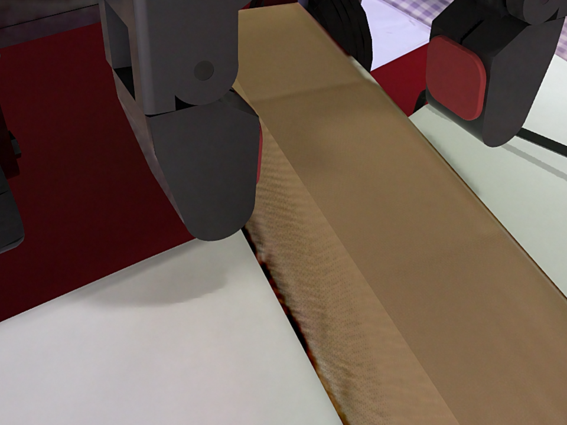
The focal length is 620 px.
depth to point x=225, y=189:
20 cm
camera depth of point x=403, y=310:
18 cm
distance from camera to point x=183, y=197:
20 cm
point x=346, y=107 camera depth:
25 cm
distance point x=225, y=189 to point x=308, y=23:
12 cm
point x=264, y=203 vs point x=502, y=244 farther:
point x=264, y=203
